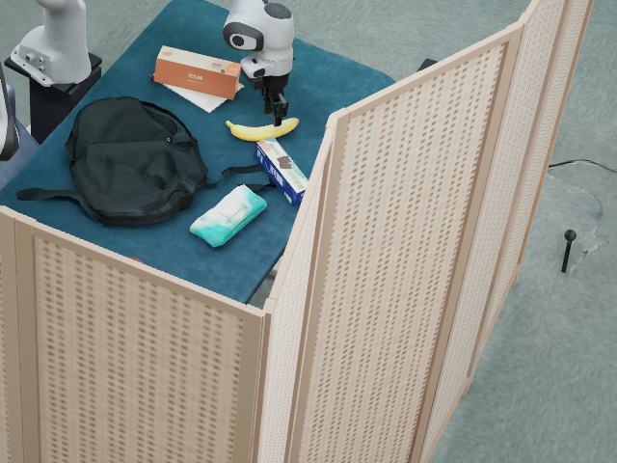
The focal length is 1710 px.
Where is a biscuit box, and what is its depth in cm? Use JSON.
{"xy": [225, 86], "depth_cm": 463.8}
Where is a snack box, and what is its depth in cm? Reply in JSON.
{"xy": [281, 168], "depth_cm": 442.8}
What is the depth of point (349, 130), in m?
3.264
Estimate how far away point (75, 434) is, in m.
3.329
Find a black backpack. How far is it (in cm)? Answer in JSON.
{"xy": [130, 166], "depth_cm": 439.8}
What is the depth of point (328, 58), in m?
4.823
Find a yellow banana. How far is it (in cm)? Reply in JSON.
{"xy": [263, 134], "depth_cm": 454.1}
